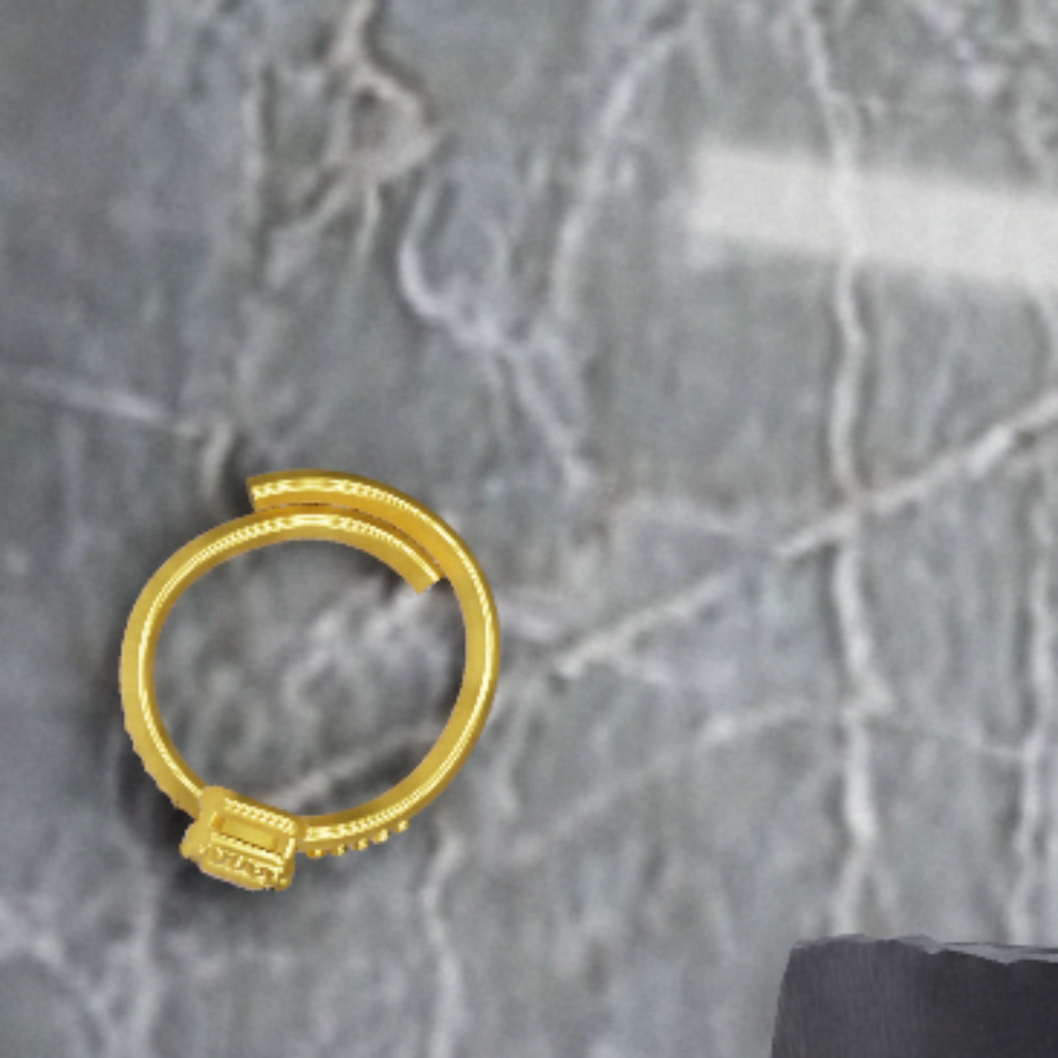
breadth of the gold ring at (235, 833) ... 0.022 meters
